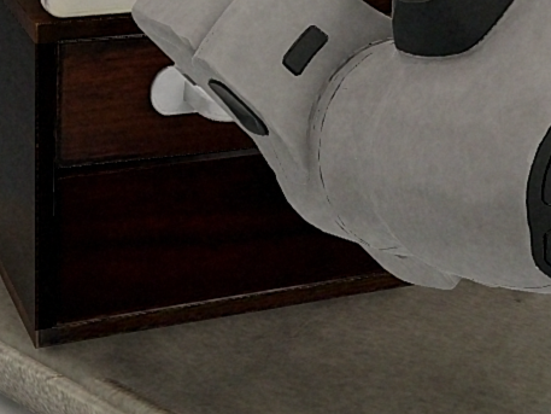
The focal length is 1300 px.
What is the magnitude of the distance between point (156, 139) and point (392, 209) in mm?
317

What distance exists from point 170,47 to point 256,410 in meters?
0.258

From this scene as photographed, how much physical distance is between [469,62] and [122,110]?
0.335 m

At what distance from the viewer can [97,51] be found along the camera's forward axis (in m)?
0.720

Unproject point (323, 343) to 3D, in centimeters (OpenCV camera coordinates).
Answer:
(3.0, 8.6, 82.9)

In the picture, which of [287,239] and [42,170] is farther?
[287,239]

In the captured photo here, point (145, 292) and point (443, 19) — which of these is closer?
point (443, 19)

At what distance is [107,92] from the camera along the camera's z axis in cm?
73.6

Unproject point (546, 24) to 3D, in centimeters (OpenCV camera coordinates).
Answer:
(8.9, -6.0, 43.0)

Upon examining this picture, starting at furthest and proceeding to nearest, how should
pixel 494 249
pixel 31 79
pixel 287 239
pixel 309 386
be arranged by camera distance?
1. pixel 287 239
2. pixel 309 386
3. pixel 31 79
4. pixel 494 249

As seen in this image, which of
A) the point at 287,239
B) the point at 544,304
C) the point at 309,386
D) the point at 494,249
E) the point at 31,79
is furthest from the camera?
the point at 544,304

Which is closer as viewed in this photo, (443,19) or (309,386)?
(443,19)

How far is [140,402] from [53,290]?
9.0 centimetres

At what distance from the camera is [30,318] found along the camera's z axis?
796 mm

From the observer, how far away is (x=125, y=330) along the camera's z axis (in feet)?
2.682

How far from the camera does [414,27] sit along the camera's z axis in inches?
18.48

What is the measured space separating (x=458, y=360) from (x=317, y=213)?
0.314 m

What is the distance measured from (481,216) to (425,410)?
0.367m

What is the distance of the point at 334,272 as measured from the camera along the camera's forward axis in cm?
86.8

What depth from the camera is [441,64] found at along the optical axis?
0.462 meters

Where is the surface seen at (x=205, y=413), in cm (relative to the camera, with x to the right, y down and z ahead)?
(-4.0, 11.9, 75.3)

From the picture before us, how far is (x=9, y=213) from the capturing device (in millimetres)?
817

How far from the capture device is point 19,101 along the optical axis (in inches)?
29.66
